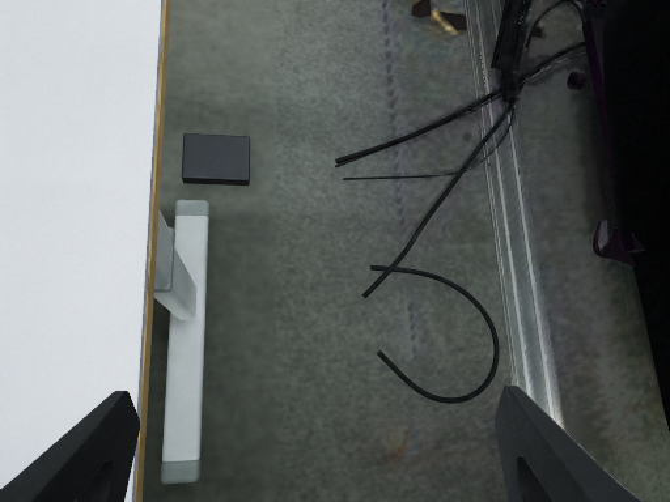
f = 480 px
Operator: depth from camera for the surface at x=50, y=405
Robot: Relative to the camera, the surface at x=50, y=405 sits at a depth of 220 millimetres.
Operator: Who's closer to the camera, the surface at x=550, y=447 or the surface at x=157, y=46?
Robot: Of the surface at x=157, y=46 and the surface at x=550, y=447, the one nearer the lens is the surface at x=550, y=447.
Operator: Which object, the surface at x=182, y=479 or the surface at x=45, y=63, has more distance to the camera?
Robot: Between the surface at x=182, y=479 and the surface at x=45, y=63, the one lying at greater depth is the surface at x=182, y=479.
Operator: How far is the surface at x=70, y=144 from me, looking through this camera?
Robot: Looking through the camera, the surface at x=70, y=144 is about 252 millimetres away.
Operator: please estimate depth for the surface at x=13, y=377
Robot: In camera coordinates, the surface at x=13, y=377 has a depth of 220 millimetres.
